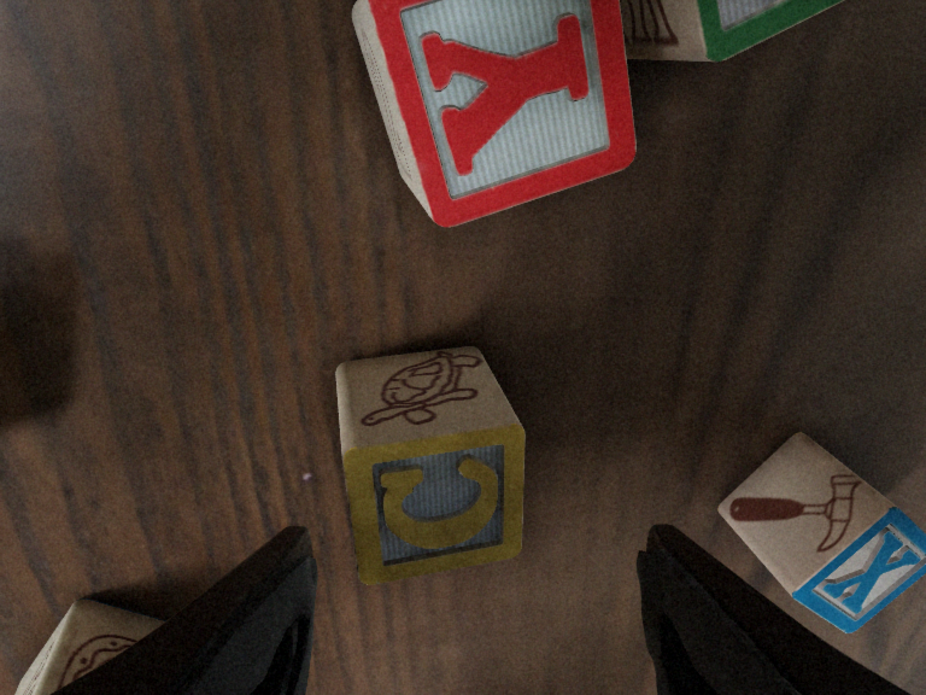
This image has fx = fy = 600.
1. how far do I still have to push forward to be even with the point at [697, 215]
Answer in cm. A rough figure will do.
The point at [697, 215]: 5 centimetres.
2. Would a move to the left bring the gripper in line with the point at [173, 187]? (Y/N)
Y.
3. how far to the yellow block at [451, 427] from the fingertips
Answer in cm. A rough figure will do.
It's 2 centimetres.
4. how much further does the gripper need to advance to be level with the point at [173, 187]
Answer in cm. A rough figure will do.
3 centimetres or so.
5. Is the point at [697, 215] rightward of where the gripper currently is? (Y/N)
Y.
6. Is the point at [435, 88] inside 20 centimetres of the manipulator's finger tips? (Y/N)
Y.
